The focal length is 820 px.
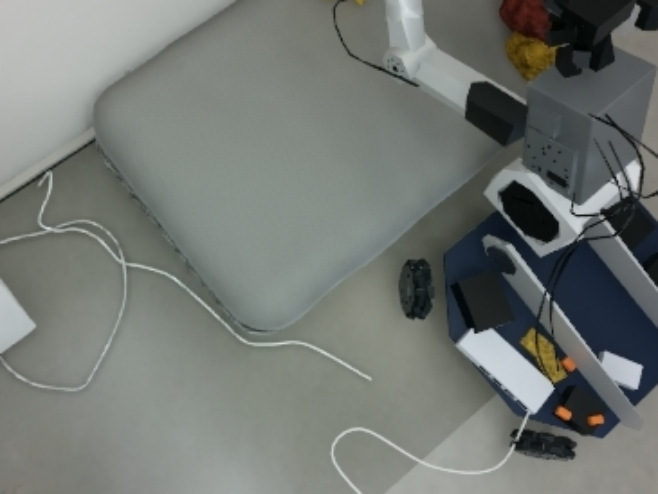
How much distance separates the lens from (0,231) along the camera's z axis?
1.946 meters

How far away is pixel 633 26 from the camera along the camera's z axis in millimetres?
1631

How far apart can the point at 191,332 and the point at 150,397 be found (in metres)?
0.183

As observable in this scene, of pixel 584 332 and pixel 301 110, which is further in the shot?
pixel 584 332

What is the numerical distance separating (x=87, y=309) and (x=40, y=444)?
329 millimetres

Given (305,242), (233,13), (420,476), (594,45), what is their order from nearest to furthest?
(594,45) → (305,242) → (233,13) → (420,476)

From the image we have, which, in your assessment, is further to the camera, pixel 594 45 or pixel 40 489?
pixel 40 489

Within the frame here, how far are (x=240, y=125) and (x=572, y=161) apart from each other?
0.691m

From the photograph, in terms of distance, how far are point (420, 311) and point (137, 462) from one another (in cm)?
75.5

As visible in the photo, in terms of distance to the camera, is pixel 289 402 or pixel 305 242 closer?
pixel 305 242

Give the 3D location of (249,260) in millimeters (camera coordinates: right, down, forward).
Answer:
(-169, 29, 1745)

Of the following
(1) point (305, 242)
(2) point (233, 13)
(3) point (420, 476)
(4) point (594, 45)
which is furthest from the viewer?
(3) point (420, 476)

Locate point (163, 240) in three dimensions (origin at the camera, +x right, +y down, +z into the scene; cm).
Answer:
(-41.3, -1.6, 202.4)

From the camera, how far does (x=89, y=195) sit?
2.014 meters

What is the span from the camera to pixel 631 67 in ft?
5.070

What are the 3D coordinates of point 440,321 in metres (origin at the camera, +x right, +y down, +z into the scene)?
(0.281, 0.189, 2.121)

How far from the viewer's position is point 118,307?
196.0 cm

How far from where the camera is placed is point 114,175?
6.693 ft

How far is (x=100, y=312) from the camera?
1.948 m

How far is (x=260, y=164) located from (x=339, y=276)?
0.305 metres

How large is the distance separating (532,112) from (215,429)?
100.9cm

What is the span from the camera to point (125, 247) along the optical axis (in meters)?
2.000

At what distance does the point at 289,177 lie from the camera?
179.2cm
